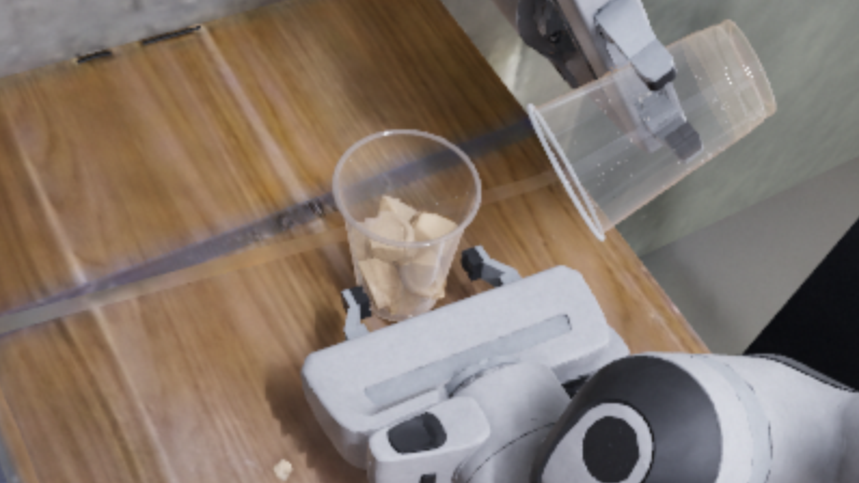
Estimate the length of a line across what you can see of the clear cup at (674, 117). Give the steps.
Physical size: about 12.5 cm
Edge pixels: (557, 176), (763, 73)
Apparent size = sqrt((763 - 557)^2 + (176 - 73)^2) = 230 px
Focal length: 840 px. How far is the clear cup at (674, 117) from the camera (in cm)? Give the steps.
Distance from the camera = focal length * physical size / apparent size = 840 * 12.5 / 230 = 45.7 cm
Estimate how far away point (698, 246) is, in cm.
182.1
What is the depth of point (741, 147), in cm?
159.7
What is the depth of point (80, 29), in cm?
68.9
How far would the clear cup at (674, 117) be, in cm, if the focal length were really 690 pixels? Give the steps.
Distance from the camera = focal length * physical size / apparent size = 690 * 12.5 / 230 = 37.5 cm
